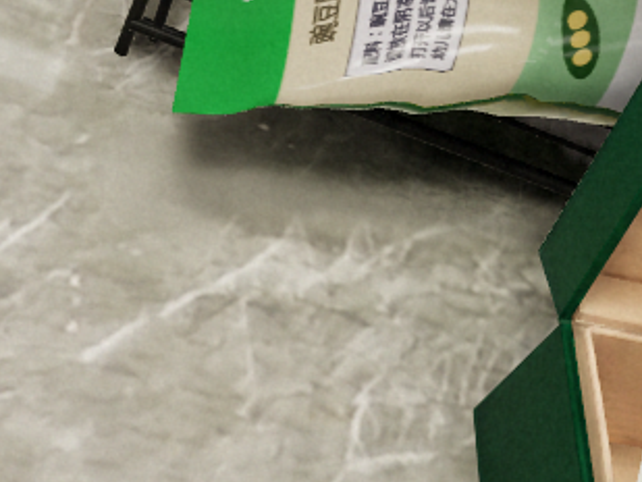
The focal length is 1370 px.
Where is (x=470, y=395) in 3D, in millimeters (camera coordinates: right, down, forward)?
(48, 49, 437)

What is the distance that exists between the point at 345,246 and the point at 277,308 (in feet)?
0.125

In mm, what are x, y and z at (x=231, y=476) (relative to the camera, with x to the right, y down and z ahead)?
(-25, 67, 390)

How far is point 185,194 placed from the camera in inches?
17.36

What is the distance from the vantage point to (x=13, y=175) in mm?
421

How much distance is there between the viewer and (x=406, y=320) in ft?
1.459

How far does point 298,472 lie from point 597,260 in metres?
0.105

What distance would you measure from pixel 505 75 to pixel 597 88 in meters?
0.033

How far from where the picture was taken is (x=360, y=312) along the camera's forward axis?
1.443ft

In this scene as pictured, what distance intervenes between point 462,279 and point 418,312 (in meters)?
0.024

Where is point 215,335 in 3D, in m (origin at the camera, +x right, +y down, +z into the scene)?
(-0.032, 0.028, 0.415)

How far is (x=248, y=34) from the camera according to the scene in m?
0.415

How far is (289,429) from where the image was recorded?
0.406m

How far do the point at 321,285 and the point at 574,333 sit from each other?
3.52 inches

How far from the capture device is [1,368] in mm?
383

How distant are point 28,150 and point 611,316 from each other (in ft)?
0.607

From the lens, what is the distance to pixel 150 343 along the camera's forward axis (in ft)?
1.328

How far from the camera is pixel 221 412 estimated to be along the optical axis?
15.77 inches
